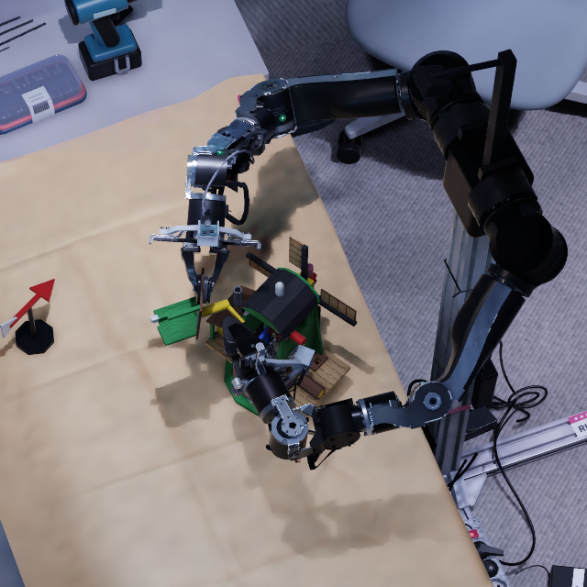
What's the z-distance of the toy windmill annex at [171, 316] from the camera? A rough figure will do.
Somewhere near 3.1 metres.
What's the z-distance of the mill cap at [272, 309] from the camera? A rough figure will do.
Somewhere near 3.2 metres.
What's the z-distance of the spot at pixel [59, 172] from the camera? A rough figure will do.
Somewhere near 3.6 metres.
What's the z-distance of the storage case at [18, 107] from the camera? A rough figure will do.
Somewhere near 3.7 metres.
